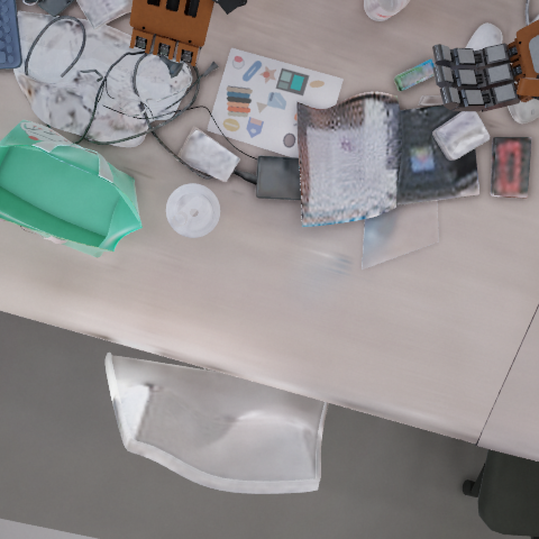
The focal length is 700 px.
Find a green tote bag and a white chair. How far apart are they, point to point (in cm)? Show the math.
Green tote bag: pixel (18, 171), depth ~ 130.8 cm
White chair: pixel (188, 419), depth ~ 141.9 cm
Difference in the image plane ~ 57.6 cm
Depth difference = 141.9 - 130.8 = 11.1 cm
Distance = sqrt(difference in the image plane**2 + depth difference**2) = sqrt(57.6**2 + 11.1**2) = 58.7 cm
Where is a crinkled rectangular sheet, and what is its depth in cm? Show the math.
Position in the image: (346, 191)
Opposite edges: (347, 98), (354, 221)
Span in pixels = sqrt((354 - 347)**2 + (221 - 98)**2) = 123 px
Actual span ~ 23.8 cm
Distance from the camera = focal length * actual span / span in pixels = 700 * 23.8 / 123 = 135.4 cm
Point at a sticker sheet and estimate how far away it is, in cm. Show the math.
Position in the image: (247, 80)
Opposite edges: (262, 148), (287, 63)
Span in pixels = sqrt((287 - 262)**2 + (148 - 63)**2) = 89 px
Actual span ~ 16.8 cm
Distance from the camera = focal length * actual span / span in pixels = 700 * 16.8 / 89 = 132.1 cm
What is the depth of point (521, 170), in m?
1.43
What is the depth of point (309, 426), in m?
1.52
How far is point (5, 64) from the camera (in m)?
1.26
